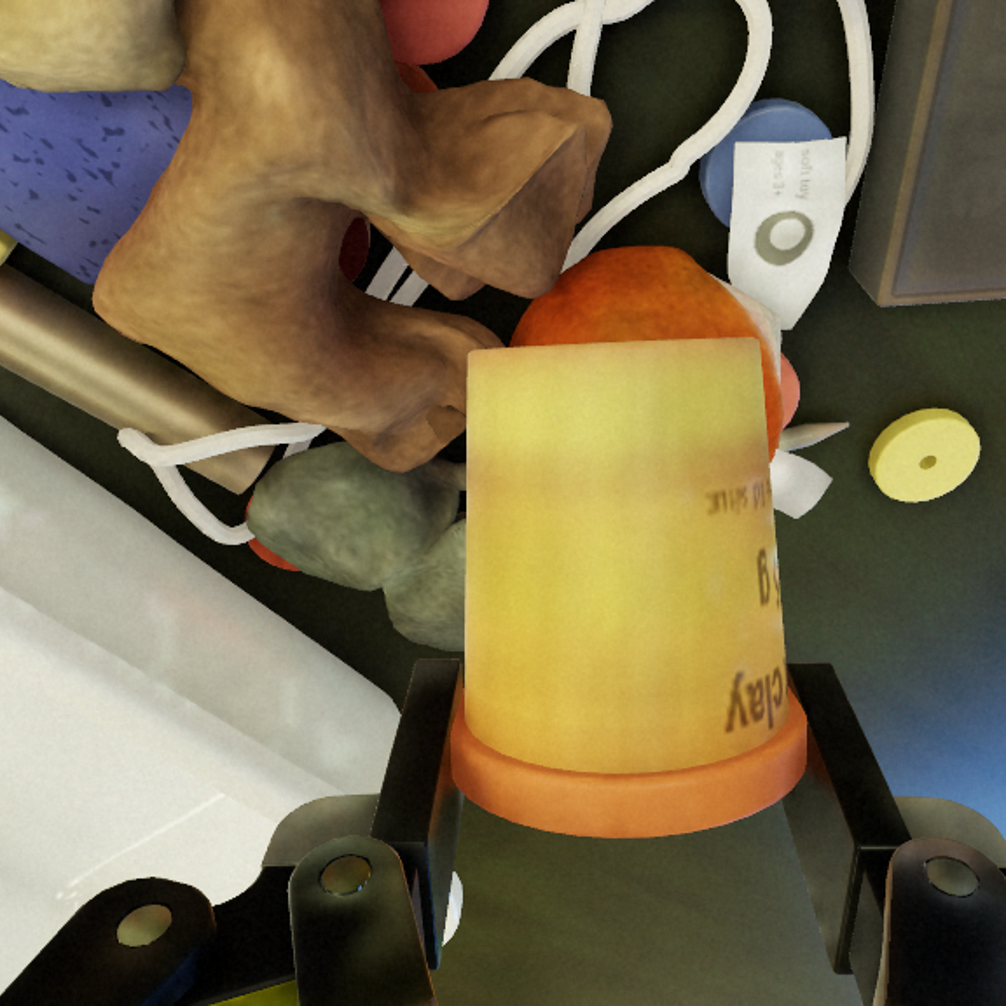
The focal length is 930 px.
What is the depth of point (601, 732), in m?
0.110
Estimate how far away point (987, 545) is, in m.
0.387
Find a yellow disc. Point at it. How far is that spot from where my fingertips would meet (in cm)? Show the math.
Where the fingertips would meet: at (621, 703), depth ≈ 14.5 cm
Yellow disc: at (921, 468), depth ≈ 34.6 cm
Ahead = object depth - fingertip depth = 34.6 - 14.5 = 20.1 cm
Right of the fingertips ≈ 12.4 cm
Down from the fingertips ≈ -4.4 cm
Straight-line distance = √(ahead² + right² + down²) = √(20.1² + 12.4² + (-4.4)²) = 24.0 cm
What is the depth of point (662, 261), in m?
0.264
